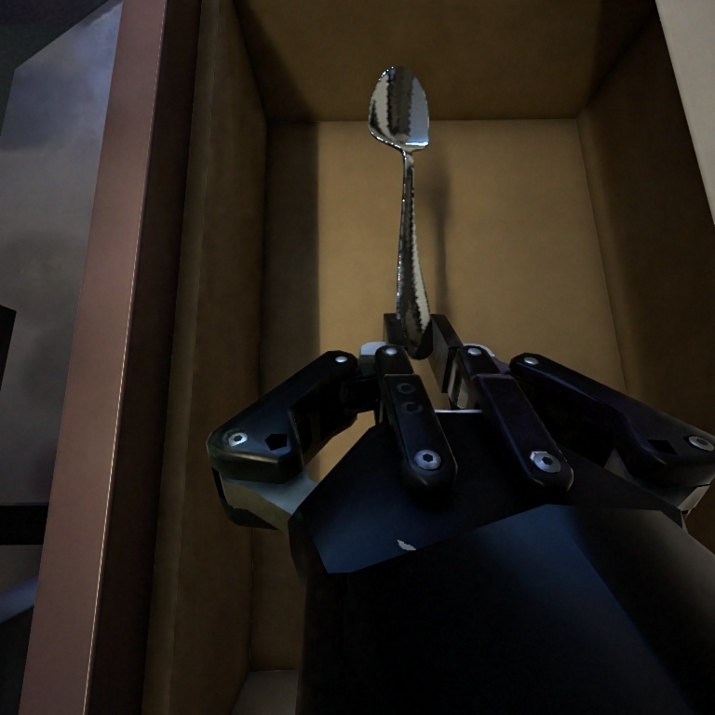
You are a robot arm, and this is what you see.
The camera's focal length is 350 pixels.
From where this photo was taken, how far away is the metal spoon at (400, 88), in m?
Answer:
It's roughly 0.200 m from the lens.
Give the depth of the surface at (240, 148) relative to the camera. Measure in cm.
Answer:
Roughly 21.5 cm.
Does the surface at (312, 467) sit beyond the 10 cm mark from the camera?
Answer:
Yep
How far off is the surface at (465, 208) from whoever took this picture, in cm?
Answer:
I'd say 27.5 cm.
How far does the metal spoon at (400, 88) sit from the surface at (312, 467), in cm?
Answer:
Straight line: 23.5 cm.
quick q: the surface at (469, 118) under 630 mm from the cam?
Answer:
Yep
